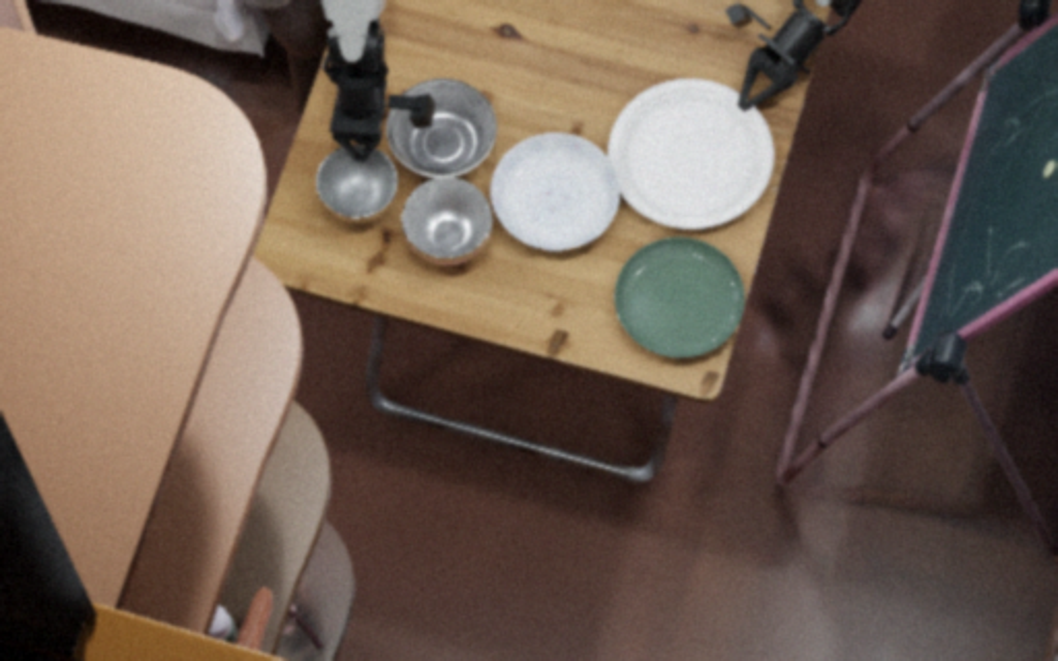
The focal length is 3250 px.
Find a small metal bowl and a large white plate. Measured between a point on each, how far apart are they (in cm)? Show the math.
Small metal bowl: pixel (352, 191), depth ≈ 456.3 cm
Large white plate: pixel (697, 158), depth ≈ 458.7 cm
Offset in the image plane ≈ 48.9 cm
Depth offset = 458.7 - 456.3 = 2.4 cm
Distance = sqrt(offset in the image plane^2 + depth offset^2) = sqrt(48.9^2 + 2.4^2) = 49.0 cm
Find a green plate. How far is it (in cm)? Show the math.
Position in the image: (689, 306)
Edge pixels: (614, 297), (743, 297)
Span in pixels = 743 - 614 = 129 px
Physical span ≈ 17.9 cm
Distance from the camera = focal length * physical span / span in pixels = 3250 * 17.9 / 129 = 451.0 cm
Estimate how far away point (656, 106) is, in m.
4.611
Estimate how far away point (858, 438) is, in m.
5.152
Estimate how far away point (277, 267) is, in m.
4.536
